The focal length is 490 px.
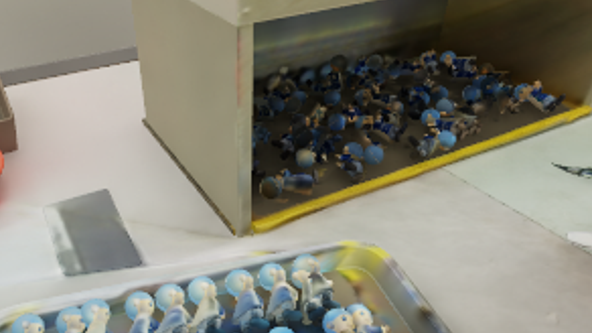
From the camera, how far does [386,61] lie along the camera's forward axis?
91.2 centimetres

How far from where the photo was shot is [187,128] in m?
0.547

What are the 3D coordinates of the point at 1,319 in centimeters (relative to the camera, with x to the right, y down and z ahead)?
(-23.8, 12.4, 36.0)

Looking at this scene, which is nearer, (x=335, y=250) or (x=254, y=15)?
(x=254, y=15)

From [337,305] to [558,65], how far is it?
59.1 centimetres

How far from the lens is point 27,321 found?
346 millimetres

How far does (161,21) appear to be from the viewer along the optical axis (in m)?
0.531

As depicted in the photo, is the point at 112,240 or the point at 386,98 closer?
the point at 112,240

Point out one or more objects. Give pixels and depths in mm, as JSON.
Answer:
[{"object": "grey rectangular slab", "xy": [90, 216], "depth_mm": 509}]

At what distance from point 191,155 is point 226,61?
171mm

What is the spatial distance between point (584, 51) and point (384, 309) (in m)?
0.543

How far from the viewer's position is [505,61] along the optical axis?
34.12 inches

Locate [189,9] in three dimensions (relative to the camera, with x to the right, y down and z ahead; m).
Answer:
(-0.101, -0.147, 0.456)

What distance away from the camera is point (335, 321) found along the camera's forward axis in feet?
1.247

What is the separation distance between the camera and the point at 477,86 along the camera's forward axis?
812 mm

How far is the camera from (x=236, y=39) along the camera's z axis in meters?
0.393

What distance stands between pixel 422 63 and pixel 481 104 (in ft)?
0.666

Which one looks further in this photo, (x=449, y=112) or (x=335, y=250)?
(x=449, y=112)
